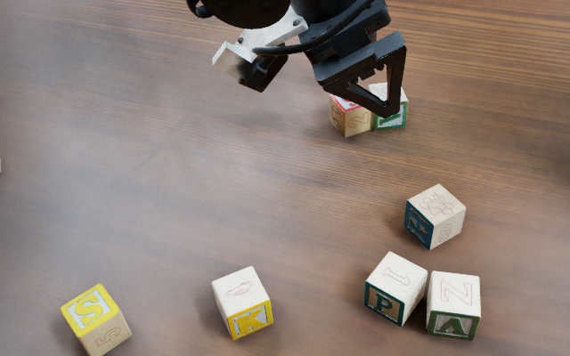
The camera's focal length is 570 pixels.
What's the as-the-crow-flies distance from the point at (425, 316) to the yellow topped block at (105, 322)? [inches] Round it. Leave out the unit.
=> 8
How far is the white block at (401, 284) to the point at (207, 240)? [inches] Round it. Leave out the unit.
=> 6
What's the length of the vector from the point at (453, 250) to the point at (28, 116)? [inches] Round it. Leave out the unit.
=> 17
distance the point at (272, 320) and the point at (446, 299)
[inches] Round it. Leave out the unit.
=> 4
